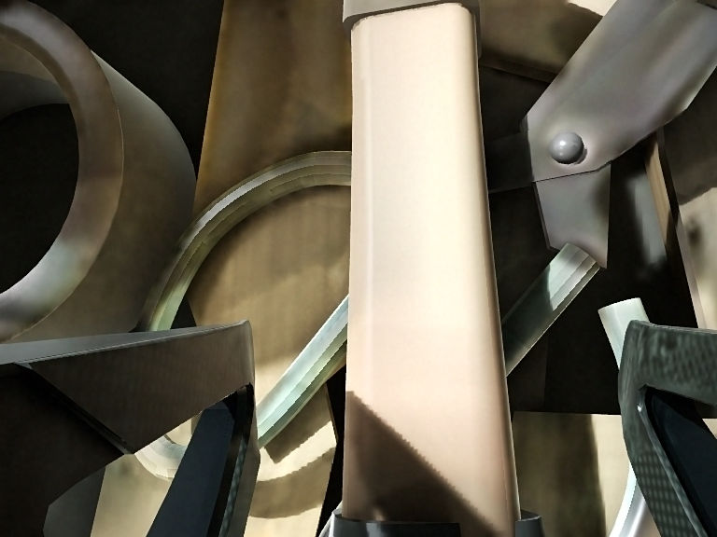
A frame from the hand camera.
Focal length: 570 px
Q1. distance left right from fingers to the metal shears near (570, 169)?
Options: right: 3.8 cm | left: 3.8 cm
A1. right: 3.8 cm

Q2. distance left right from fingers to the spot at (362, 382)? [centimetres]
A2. Left: 1.2 cm

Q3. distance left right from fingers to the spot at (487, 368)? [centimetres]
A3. Right: 1.1 cm

